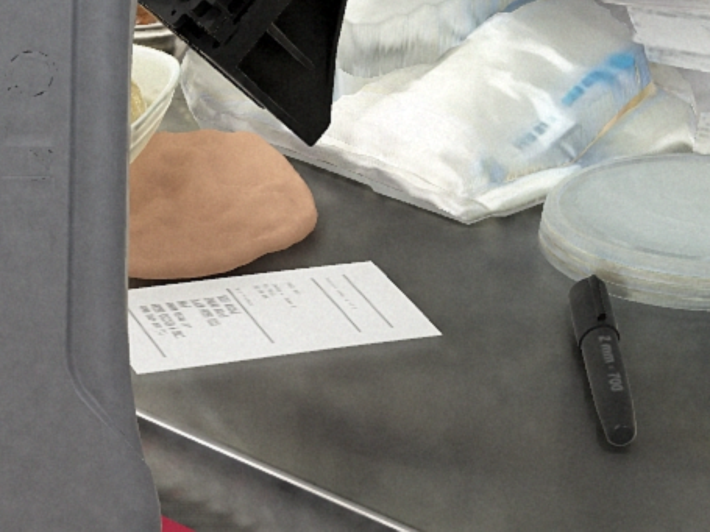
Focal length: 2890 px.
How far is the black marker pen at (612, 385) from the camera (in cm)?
114.1
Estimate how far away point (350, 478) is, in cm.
106.1
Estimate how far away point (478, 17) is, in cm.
140.5
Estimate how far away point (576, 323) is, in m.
1.173
